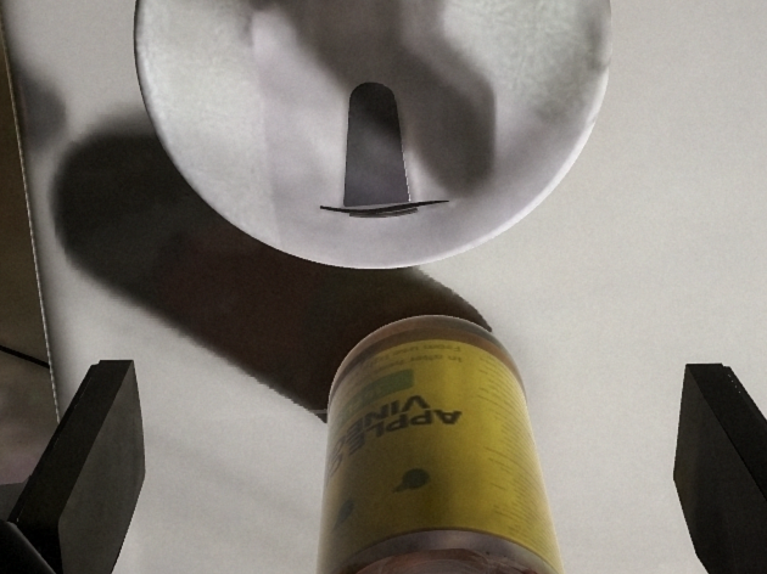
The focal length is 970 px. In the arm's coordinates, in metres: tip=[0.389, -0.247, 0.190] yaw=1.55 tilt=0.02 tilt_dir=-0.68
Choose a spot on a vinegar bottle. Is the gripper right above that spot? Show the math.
Vinegar bottle: pixel (409, 410)
Spot straight below the gripper: (395, 86)
Gap right in the picture ≈ 0.005 m
Gap up in the picture ≈ -0.083 m
Picture right, in the arm's axes = (cos(yaw), sin(yaw)) = (cos(1.55), sin(1.55)) = (0.021, 1.000)
Picture up, in the arm's axes = (-sin(yaw), cos(yaw)) = (-1.000, 0.021)
Move = gap right × picture right + gap up × picture up = 0.005 × (0.021, 1.000) + (-0.083) × (-1.000, 0.021) = (0.083, 0.003) m
New position = tip + move = (0.389, -0.247) + (0.083, 0.003) = (0.472, -0.244) m
Length of the move = √(0.083² + 0.003²) = 0.083 m
Lined up (within 0.02 m)? 0.083 ≥ 0.02, so no
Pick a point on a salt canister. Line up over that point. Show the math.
Salt canister: pixel (287, 61)
Spot straight below the gripper: (395, 86)
Gap right in the picture ≈ -0.020 m
Gap up in the picture ≈ 0.045 m
Picture right, in the arm's axes = (cos(yaw), sin(yaw)) = (cos(1.55), sin(1.55)) = (0.021, 1.000)
Picture up, in the arm's axes = (-sin(yaw), cos(yaw)) = (-1.000, 0.021)
Move = gap right × picture right + gap up × picture up = -0.020 × (0.021, 1.000) + 0.045 × (-1.000, 0.021) = (-0.045, -0.019) m
New position = tip + move = (0.389, -0.247) + (-0.045, -0.019) = (0.344, -0.266) m
Length of the move = √((-0.045)² + (-0.019)²) = 0.049 m
Lined up before moving (within 0.02 m)? 0.049 ≥ 0.02, so no
